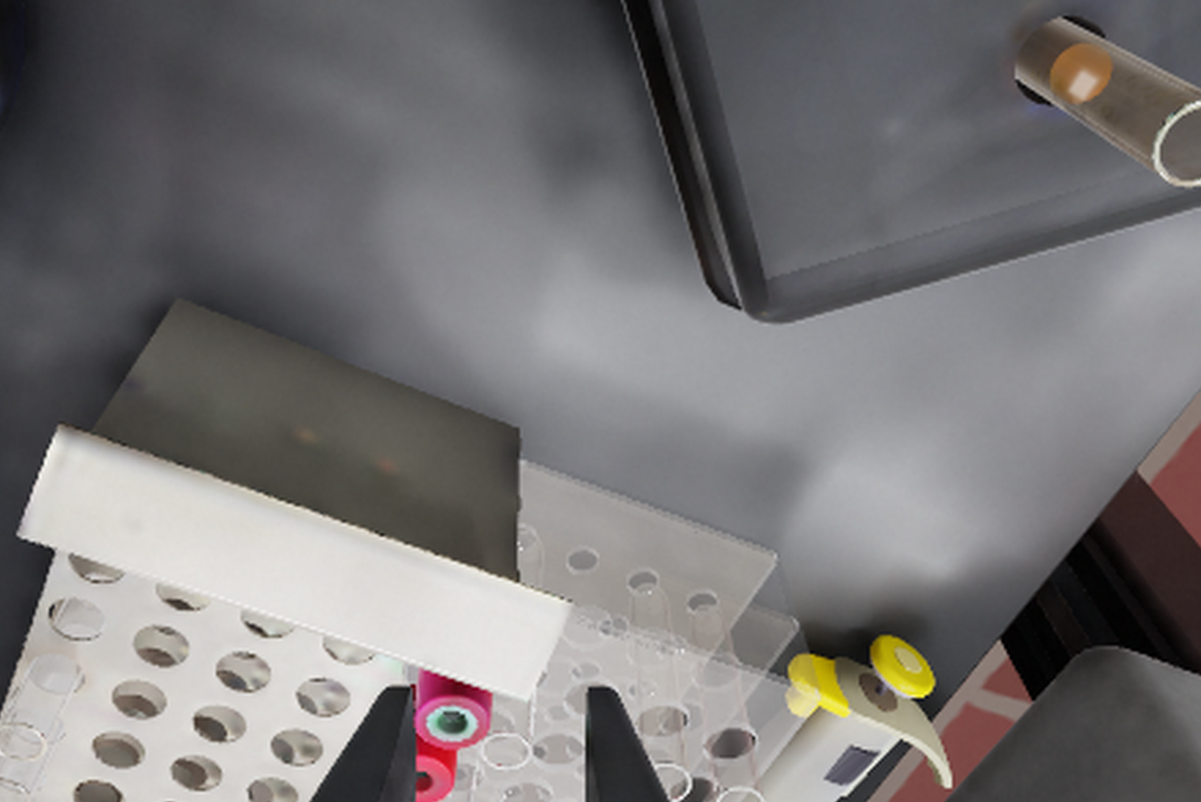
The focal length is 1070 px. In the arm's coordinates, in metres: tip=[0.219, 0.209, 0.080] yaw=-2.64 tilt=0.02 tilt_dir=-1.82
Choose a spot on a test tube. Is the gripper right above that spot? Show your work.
Test tube: pixel (1101, 80)
Going straight down, the gripper lands at: (516, 216)
Error right in the picture ≈ 0.084 m
Error up in the picture ≈ 0.061 m
Picture right, in the arm's axes = (cos(yaw), sin(yaw)) = (cos(-2.64), sin(-2.64)) = (-0.877, -0.481)
Picture up, in the arm's axes = (-sin(yaw), cos(yaw)) = (0.481, -0.877)
Move = error right * picture right + error up * picture up = 0.084 * (-0.877, -0.481) + 0.061 * (0.481, -0.877) = (-0.044, -0.094) m
Goal = tip + move = (0.219, 0.209) + (-0.044, -0.094) = (0.175, 0.115) m
Distance to move = sqrt((-0.044)^2 + (-0.094)^2) = 0.104 m
Lined up (within 0.02 m)? 0.104 >= 0.02, so no
